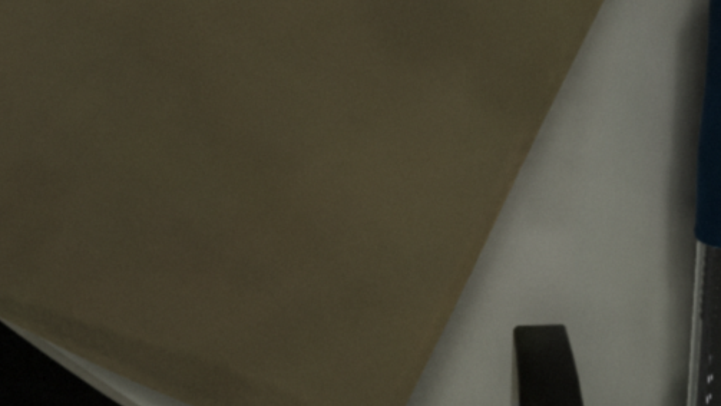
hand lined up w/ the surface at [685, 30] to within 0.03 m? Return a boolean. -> false
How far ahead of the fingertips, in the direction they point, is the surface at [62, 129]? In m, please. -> 0.032
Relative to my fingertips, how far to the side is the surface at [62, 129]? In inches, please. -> 3.6 left
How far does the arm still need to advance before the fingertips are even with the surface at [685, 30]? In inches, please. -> 1.3
